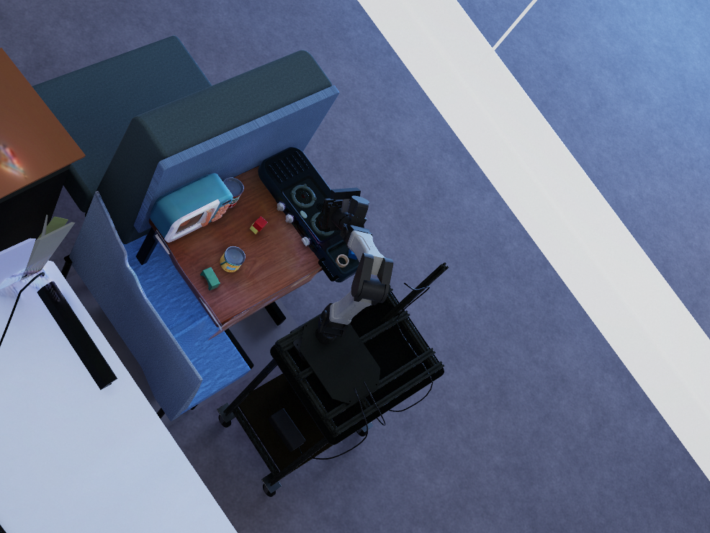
[request] how far away is the spot at pixel (211,270) from the spot at pixel (62,272)
Report lengths in feet.
[reply] about 2 feet
[request] What's the depth of the spot at pixel (318,233) in this frame in feet?
[reply] about 11 feet
[request] The spot at pixel (299,258) is how far from the camera in feet?
[reply] about 11 feet
[request] Estimate depth: the spot at pixel (132,228). Report lengths in feet.
[reply] about 11 feet
[request] camera to the spot at pixel (62,272) distance pls
Report lengths in feet.
[reply] about 12 feet
[request] Depth reading at the spot at pixel (284,191) in feet?
[reply] about 11 feet
[request] Please compute the straight-line distance between the spot at pixel (299,258) and the spot at pixel (132,228). Report lengths in feet.
[reply] about 2 feet
[request] What's the depth of the spot at pixel (245,238) in this frame in feet?
[reply] about 11 feet
